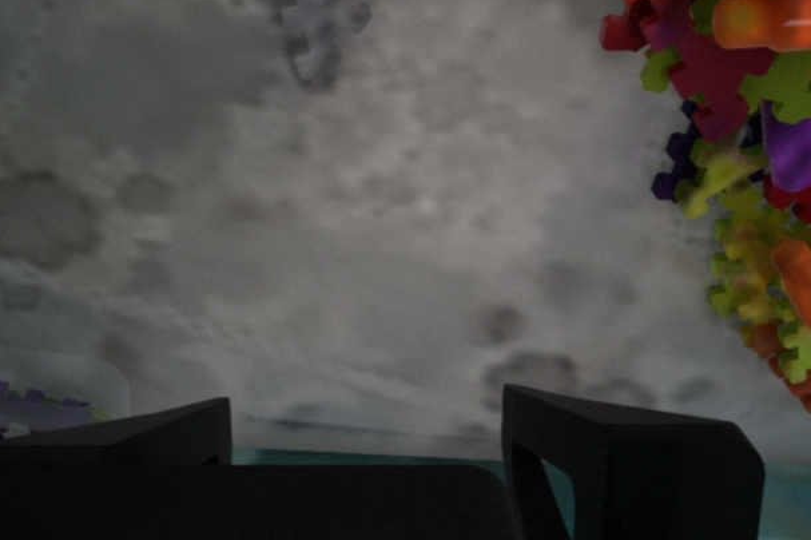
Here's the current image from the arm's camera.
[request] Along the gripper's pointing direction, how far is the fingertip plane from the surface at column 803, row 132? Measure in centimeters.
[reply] 8.5
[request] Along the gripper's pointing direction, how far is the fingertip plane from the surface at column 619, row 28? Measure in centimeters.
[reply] 6.0
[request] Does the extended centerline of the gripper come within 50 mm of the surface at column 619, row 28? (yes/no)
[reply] No.
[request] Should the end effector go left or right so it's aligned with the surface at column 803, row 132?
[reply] right
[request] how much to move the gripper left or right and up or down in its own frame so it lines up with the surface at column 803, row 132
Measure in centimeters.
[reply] 12.4 right, then 4.6 up
